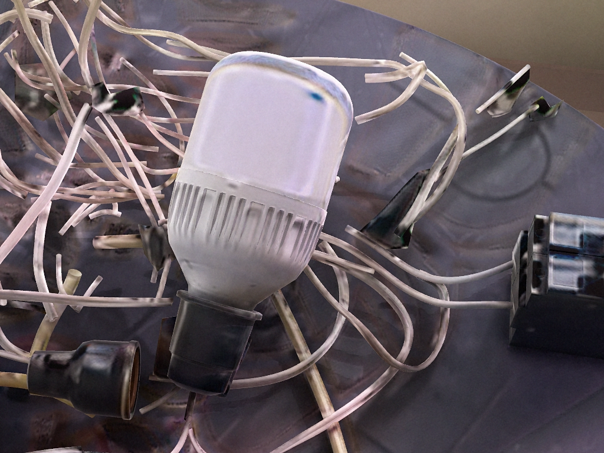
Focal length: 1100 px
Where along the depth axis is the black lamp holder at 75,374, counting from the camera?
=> 56.7 centimeters.
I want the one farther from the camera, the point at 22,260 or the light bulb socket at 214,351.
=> The point at 22,260.
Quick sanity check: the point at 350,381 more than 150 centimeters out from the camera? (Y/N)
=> N.
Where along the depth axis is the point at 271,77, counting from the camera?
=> 55.7 centimeters.
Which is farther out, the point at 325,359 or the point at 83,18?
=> The point at 83,18.
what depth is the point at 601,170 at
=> 73.0 centimeters.
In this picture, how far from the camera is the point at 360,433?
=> 62.0 centimeters.
